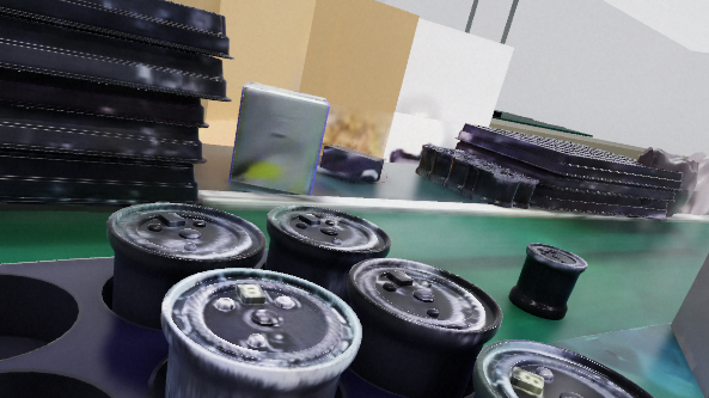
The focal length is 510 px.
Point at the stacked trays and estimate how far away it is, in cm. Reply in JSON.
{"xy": [598, 167], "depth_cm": 121.9}
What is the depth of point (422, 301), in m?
0.232
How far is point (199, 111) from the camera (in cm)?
66.1
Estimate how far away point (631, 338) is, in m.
0.612
